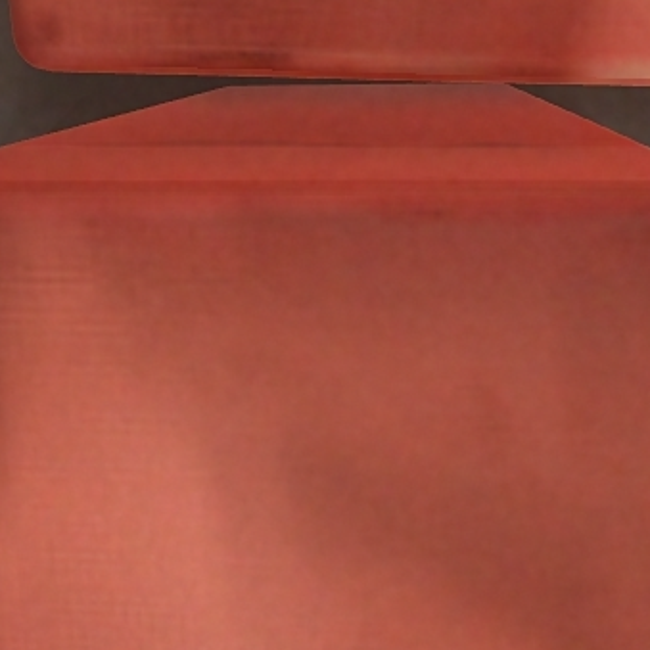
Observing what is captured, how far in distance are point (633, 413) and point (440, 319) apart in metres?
0.021

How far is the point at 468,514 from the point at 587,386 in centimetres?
1.8

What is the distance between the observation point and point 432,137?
120mm

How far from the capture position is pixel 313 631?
0.096 m

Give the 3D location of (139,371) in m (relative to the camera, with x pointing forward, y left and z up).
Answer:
(0.090, 0.019, -0.004)

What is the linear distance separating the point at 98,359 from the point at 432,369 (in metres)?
0.033

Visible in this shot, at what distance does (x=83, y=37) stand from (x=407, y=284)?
0.162 feet

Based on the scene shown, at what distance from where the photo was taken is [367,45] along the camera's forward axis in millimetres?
97

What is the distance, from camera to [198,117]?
0.158 metres

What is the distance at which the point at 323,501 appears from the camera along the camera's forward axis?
92 millimetres

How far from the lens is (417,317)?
0.279ft

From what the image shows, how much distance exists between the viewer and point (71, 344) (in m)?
0.090

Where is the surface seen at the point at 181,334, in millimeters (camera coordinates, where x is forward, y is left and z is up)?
(89, 14, -1)

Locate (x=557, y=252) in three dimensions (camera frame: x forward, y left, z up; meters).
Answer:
(0.082, -0.022, 0.007)

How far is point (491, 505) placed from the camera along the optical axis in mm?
90

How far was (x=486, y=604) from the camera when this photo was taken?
9.3 centimetres
